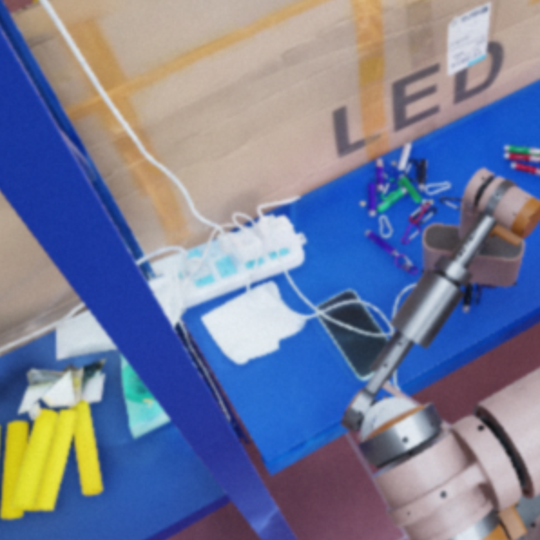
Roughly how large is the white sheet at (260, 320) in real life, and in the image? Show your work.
True size ≈ 12.4 cm
Endpoints: (218, 344), (286, 306)
Size in the image = √((286 - 218)² + (344 - 306)²) = 78 px
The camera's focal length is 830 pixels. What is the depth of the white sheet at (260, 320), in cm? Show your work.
Depth = focal length · true size / size in the image = 830 · 12.4 / 78 = 131.9 cm
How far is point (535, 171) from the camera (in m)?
1.46
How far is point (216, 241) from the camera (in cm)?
138.7
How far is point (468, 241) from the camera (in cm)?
106.9
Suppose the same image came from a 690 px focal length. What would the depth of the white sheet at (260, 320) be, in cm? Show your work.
Depth = focal length · true size / size in the image = 690 · 12.4 / 78 = 109.7 cm
